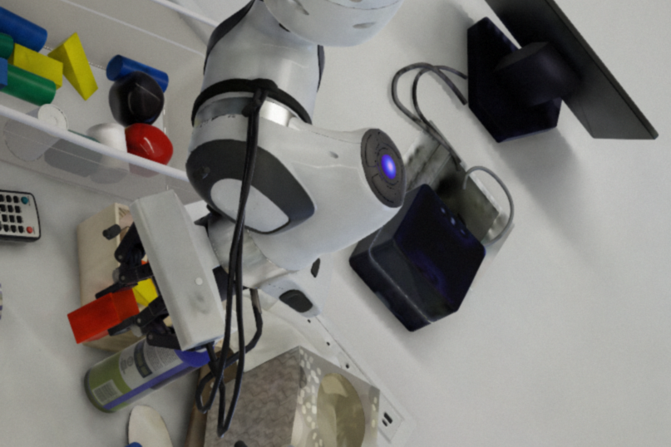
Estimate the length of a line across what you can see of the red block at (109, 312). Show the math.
Physical span ≈ 6.6 cm
Edges: (73, 331), (135, 299)
Apparent span = √((135 - 73)² + (331 - 299)²) = 70 px
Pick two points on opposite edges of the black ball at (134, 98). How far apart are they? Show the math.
Physical span ≈ 5.8 cm
Edges: (108, 101), (163, 95)
Apparent span = √((163 - 108)² + (101 - 95)²) = 55 px
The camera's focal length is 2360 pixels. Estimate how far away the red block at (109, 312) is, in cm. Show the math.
Distance = focal length × physical span / apparent span = 2360 × 6.6 / 70 = 222.5 cm
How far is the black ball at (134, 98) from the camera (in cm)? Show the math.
Distance = focal length × physical span / apparent span = 2360 × 5.8 / 55 = 248.9 cm
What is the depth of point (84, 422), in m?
2.283
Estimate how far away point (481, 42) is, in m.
3.001
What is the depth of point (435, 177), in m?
2.844
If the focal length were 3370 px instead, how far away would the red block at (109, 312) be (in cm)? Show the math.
Distance = focal length × physical span / apparent span = 3370 × 6.6 / 70 = 317.7 cm
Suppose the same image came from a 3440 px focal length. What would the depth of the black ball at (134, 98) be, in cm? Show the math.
Distance = focal length × physical span / apparent span = 3440 × 5.8 / 55 = 362.8 cm
